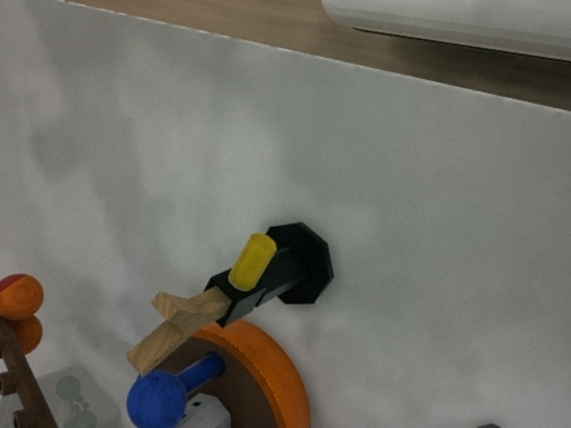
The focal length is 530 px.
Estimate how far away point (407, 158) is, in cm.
28.7
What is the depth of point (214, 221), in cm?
36.9
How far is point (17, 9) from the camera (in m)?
0.443
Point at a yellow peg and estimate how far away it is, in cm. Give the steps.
Position in the image: (257, 253)
Edges: (237, 287), (267, 235)
Span in pixels = √((267 − 237)² + (287 − 235)²) = 60 px
Real span ≈ 3.1 cm
Depth = focal length × real span ÷ span in pixels = 530 × 3.1 ÷ 60 = 27.4 cm
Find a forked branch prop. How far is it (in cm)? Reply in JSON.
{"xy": [151, 352], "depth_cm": 24.3}
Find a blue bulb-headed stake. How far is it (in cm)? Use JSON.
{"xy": [165, 406], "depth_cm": 28.7}
